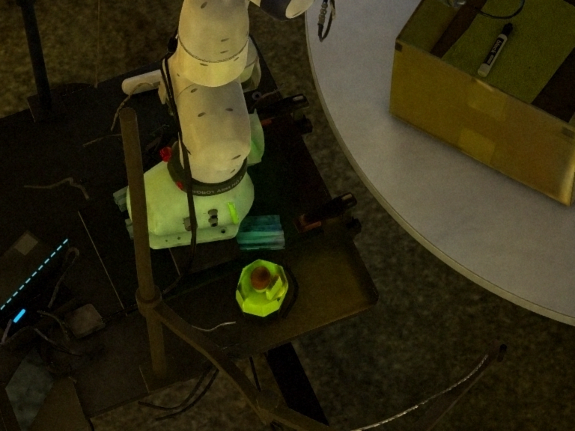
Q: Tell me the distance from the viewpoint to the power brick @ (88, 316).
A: ~3.76 m
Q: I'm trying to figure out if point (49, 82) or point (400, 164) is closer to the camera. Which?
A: Point (400, 164)
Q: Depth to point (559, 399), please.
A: ~4.51 m
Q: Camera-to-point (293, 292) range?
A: ~3.81 m
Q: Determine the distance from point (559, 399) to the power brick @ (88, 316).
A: ~1.20 m
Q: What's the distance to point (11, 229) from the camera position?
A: ~3.86 m
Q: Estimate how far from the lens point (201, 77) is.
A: ~3.39 m
